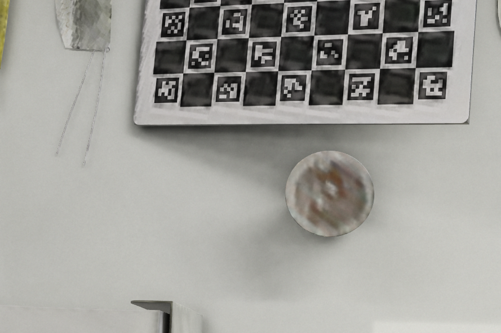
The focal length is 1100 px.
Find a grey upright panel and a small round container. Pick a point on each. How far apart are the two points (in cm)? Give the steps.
Grey upright panel: at (182, 323), depth ≈ 56.7 cm
Small round container: at (337, 201), depth ≈ 60.0 cm
Difference across the image ≈ 10.3 cm
Depth difference = 60.0 - 56.7 = 3.3 cm
Total distance = √(difference across the image² + depth difference²) = √(10.3² + 3.3²) = 10.8 cm
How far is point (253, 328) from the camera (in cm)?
64.0
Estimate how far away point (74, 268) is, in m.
0.65
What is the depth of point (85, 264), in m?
0.65
